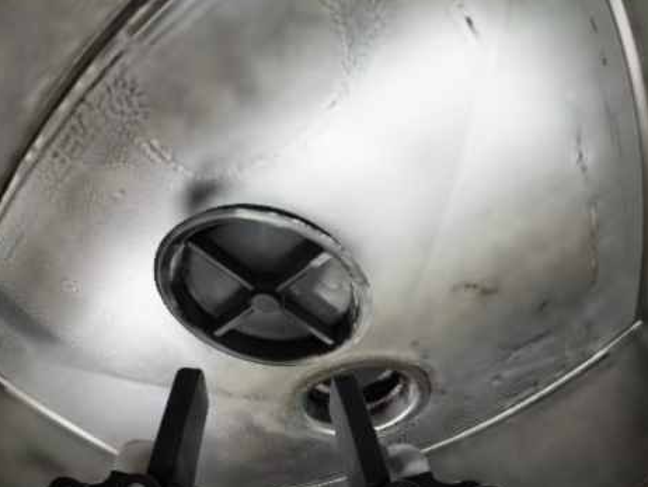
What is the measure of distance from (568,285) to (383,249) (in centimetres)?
14.3

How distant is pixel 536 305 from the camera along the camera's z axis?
20.4cm

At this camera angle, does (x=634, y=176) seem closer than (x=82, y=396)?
Yes

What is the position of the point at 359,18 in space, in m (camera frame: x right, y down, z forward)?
(0.015, -0.083, 0.111)

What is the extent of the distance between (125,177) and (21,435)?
27.7cm

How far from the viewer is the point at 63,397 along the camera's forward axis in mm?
219

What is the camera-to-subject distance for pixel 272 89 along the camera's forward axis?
0.123m

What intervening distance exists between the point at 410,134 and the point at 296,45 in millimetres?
58

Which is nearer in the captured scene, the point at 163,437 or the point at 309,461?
the point at 163,437

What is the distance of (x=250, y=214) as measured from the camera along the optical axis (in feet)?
0.401

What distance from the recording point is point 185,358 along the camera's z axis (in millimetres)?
202

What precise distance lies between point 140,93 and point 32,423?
0.312 m

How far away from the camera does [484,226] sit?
0.168m

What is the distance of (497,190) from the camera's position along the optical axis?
0.157 metres

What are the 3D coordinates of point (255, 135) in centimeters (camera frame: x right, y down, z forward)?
(-2.6, -4.3, 13.2)

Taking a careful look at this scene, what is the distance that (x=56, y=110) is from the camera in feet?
0.359

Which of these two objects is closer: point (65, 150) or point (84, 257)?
point (65, 150)
